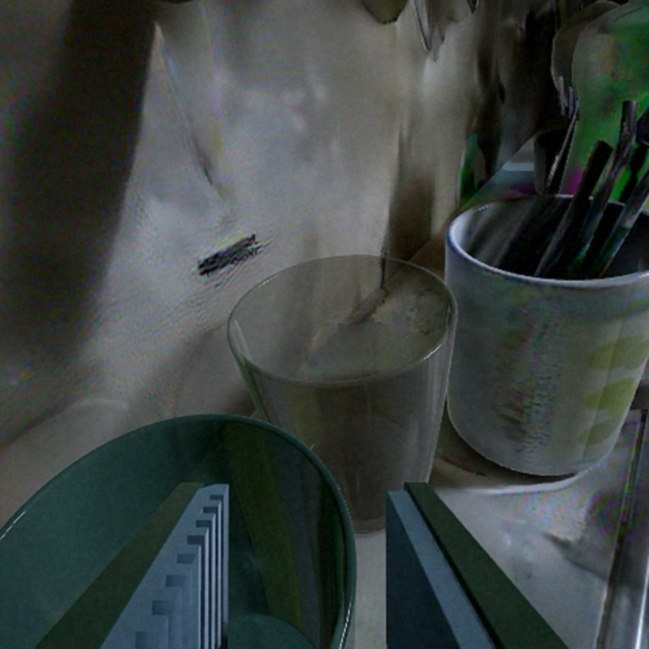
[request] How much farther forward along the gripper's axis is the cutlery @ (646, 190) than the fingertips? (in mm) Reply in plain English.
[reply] Moving straight along its axis, the tool tip reaches the level of the cutlery @ (646, 190) after 102 millimeters.
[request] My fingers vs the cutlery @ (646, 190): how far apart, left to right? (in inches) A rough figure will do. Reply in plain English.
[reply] The off-center distance of the cutlery @ (646, 190) from the gripper centerline is 5 inches right.
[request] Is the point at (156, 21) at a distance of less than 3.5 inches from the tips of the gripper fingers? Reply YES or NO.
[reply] NO
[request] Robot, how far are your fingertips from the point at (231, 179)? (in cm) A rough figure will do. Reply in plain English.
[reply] The separation between the fingertips and the point at (231, 179) measures 18 centimeters.
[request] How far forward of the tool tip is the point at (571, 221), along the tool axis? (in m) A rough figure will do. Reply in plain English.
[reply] The fingertips would come level with the point at (571, 221) after a forward move of 0.12 meters.
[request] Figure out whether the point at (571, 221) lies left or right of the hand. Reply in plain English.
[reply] From the hand's current position, the point at (571, 221) is to the right.
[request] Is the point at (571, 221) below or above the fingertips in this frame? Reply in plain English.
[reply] In the frame, the point at (571, 221) is above the fingertips.
